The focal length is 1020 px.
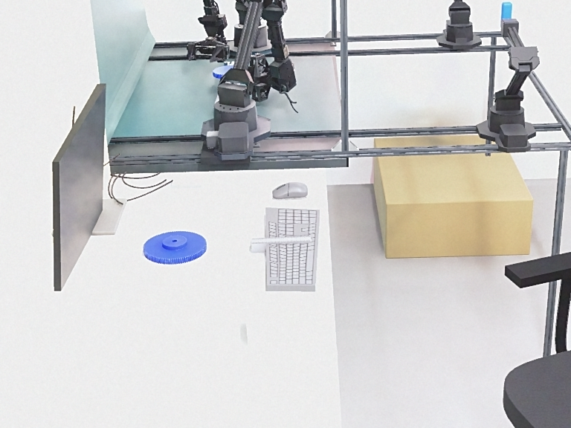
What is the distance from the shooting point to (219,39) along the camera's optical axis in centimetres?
369.9

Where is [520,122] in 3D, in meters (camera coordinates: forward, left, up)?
(2.942, -0.677, 0.265)

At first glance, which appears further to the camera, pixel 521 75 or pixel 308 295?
pixel 521 75

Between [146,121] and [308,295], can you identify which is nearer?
[308,295]

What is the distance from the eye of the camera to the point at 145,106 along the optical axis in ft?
11.072

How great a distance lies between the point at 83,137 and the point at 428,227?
6.047 feet

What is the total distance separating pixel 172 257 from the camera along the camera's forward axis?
2388 mm

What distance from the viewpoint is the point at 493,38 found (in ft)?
13.034

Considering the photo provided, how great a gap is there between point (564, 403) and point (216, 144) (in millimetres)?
1209

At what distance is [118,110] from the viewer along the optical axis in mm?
3219

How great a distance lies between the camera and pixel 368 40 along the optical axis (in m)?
3.984

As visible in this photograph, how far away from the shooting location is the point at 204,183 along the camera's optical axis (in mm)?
2816

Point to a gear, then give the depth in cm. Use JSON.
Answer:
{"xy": [184, 246], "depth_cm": 243.3}

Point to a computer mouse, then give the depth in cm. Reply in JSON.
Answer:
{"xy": [287, 193], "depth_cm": 268.6}

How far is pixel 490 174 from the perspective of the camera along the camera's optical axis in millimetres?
4010

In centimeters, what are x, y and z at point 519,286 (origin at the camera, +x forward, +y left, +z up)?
(232.6, -53.4, -16.5)

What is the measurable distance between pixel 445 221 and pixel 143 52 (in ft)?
4.232

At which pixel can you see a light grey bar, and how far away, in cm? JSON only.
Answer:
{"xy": [257, 247], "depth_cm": 242.1}

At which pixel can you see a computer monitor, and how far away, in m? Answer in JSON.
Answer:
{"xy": [81, 217], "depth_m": 2.374}

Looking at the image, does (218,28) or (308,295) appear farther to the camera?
(218,28)

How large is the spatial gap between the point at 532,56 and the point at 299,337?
113.5 cm

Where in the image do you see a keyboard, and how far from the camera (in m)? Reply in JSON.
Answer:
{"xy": [291, 276], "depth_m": 2.271}
